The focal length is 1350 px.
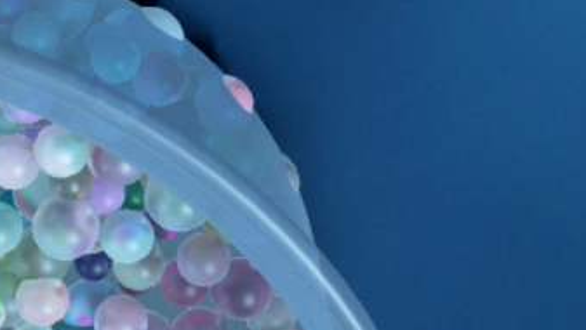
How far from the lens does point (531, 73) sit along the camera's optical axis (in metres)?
0.200

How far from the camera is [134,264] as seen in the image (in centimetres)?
20.2

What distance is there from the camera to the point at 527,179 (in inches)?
8.27

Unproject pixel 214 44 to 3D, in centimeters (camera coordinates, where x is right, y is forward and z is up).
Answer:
(-1.2, 19.8, 1.8)

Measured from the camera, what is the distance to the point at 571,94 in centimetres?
20.2

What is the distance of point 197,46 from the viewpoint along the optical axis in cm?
19.8

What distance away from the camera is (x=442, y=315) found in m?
0.223

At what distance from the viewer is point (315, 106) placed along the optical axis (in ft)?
0.667

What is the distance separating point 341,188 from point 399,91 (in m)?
0.019

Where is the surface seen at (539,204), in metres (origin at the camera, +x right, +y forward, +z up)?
(0.038, 0.212, -0.006)

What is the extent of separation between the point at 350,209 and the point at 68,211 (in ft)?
0.153

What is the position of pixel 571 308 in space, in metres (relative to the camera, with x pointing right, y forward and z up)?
(0.045, 0.223, -0.023)

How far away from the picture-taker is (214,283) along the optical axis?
0.678ft

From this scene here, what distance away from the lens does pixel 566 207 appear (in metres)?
0.213
